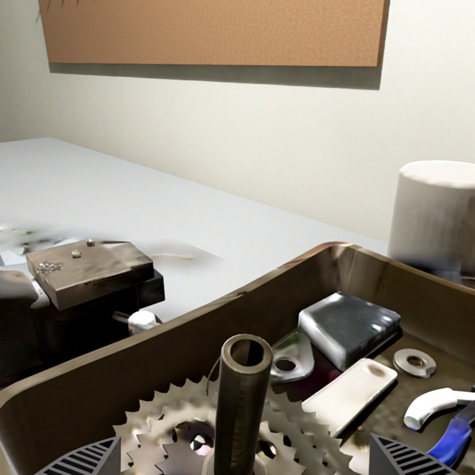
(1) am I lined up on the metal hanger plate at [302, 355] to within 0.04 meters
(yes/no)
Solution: no
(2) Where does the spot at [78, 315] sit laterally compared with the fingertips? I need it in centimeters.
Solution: 15.3 centimeters to the left
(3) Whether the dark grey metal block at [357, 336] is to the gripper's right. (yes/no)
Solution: yes
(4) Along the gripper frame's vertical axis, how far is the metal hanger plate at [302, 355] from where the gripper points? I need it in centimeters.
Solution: 4.2 centimeters down
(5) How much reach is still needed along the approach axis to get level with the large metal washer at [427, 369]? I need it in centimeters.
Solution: 21.2 centimeters
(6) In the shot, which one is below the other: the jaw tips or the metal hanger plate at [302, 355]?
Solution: the jaw tips
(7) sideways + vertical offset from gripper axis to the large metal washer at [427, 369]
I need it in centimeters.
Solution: 17.1 centimeters to the right and 4.9 centimeters down
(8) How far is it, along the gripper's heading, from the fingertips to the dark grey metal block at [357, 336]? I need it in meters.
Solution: 0.226 meters
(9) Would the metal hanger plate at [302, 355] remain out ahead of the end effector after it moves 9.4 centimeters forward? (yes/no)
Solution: yes
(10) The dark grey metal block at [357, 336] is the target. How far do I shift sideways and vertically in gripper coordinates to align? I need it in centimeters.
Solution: 11.0 centimeters to the right and 2.3 centimeters down
